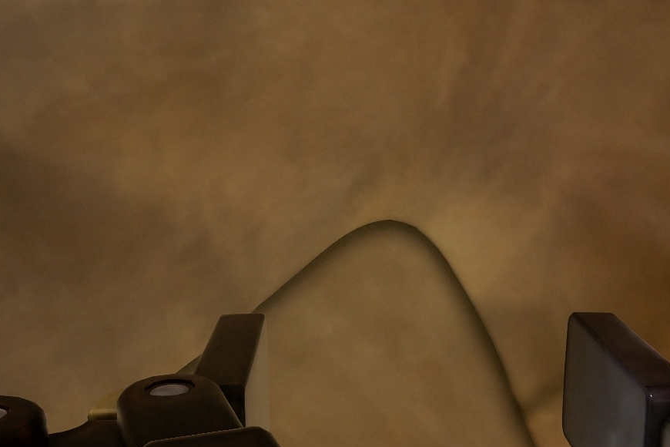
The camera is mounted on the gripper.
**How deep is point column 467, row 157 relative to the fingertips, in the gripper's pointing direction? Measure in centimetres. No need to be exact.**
7cm or so.

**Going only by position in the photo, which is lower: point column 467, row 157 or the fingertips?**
The fingertips are lower in the photo.

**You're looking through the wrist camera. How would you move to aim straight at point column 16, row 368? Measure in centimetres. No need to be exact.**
The move is 9cm to the left and 2cm down.

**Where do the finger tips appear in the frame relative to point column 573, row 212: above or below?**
In the frame, the finger tips are below point column 573, row 212.

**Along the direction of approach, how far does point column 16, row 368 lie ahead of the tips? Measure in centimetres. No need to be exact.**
Something like 4cm.

